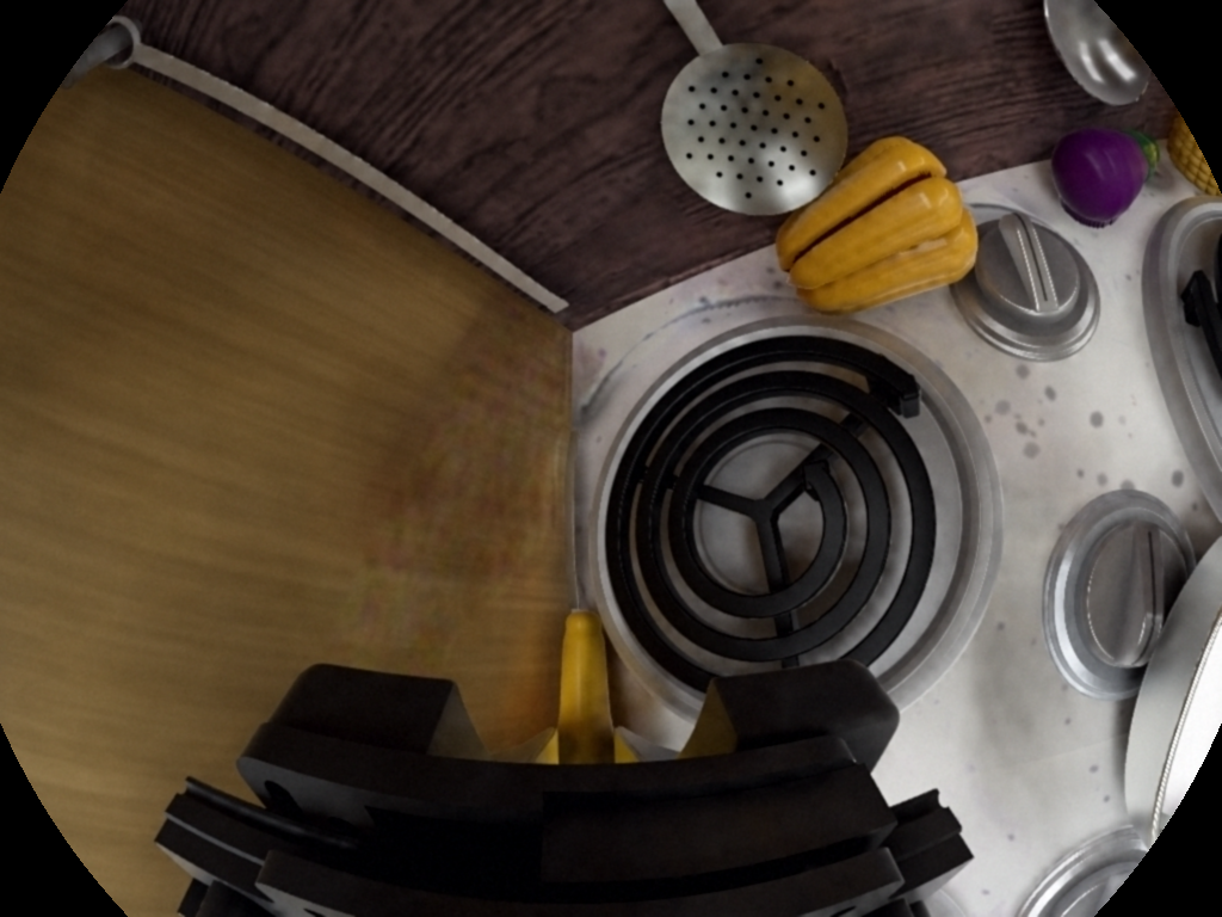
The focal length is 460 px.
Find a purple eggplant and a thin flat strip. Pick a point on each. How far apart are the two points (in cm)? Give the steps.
Purple eggplant: at (1069, 213), depth ≈ 8.5 cm
Thin flat strip: at (568, 540), depth ≈ 17.6 cm
Offset in the image plane ≈ 21.2 cm
Depth offset = 17.6 − 8.5 = 9.1 cm
Total distance = √(offset in the image plane² + depth offset²) = √(21.2² + 9.1²) = 23.1 cm
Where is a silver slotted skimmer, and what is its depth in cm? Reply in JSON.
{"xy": [777, 121], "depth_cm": 10.3}
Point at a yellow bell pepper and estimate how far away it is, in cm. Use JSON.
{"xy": [901, 242], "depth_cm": 9.5}
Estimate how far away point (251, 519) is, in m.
0.09
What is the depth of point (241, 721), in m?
0.07
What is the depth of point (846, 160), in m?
0.12
